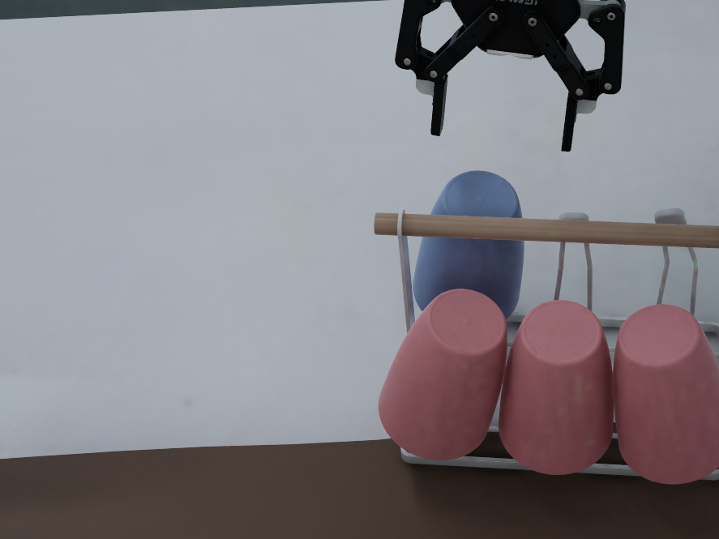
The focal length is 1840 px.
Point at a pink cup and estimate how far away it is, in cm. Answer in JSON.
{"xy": [665, 442], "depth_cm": 118.3}
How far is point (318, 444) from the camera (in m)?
1.303
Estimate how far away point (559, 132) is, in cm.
153.1
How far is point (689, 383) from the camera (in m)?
1.160
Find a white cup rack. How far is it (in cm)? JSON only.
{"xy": [564, 232], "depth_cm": 120.5}
